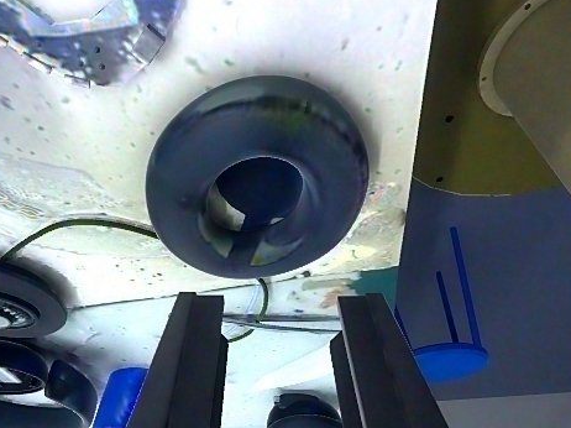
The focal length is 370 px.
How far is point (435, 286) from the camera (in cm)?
165.8
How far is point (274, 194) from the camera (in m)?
0.156
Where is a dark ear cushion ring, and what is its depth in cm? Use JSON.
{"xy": [296, 172], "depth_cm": 14.7}
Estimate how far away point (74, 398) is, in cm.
30.8
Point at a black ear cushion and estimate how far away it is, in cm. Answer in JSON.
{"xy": [307, 418], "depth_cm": 36.1}
